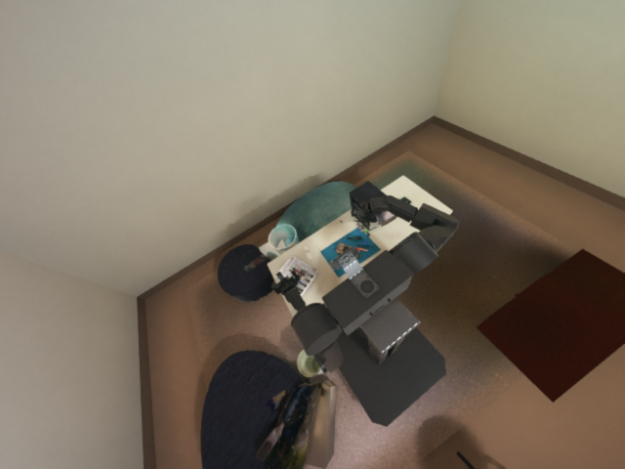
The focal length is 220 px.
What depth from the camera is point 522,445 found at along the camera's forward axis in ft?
4.269

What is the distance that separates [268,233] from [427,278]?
1.756 metres

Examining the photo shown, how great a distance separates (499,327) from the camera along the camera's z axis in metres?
1.619

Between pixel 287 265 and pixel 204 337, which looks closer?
pixel 287 265

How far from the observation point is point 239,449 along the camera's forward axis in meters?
1.342

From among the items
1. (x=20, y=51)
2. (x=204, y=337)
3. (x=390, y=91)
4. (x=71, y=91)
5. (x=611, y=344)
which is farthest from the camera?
(x=390, y=91)

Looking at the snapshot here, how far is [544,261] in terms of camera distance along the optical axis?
70.44 inches

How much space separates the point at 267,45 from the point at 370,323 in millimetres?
1898

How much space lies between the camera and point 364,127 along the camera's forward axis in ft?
8.121

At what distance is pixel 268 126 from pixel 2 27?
1389 millimetres

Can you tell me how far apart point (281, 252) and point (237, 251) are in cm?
51.3

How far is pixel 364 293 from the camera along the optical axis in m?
0.641

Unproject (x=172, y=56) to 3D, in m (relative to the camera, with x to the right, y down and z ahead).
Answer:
(-0.865, -1.099, 1.348)

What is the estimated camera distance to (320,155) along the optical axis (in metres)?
2.432

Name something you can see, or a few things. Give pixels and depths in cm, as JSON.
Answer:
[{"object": "white tool tray", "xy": [285, 271], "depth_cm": 145.2}, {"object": "blue mat", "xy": [373, 249], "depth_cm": 140.0}]

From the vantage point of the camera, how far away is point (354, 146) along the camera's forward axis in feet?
8.492

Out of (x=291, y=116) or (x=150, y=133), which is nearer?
(x=150, y=133)

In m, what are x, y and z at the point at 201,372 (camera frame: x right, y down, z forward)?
(-0.992, 1.236, 1.956)
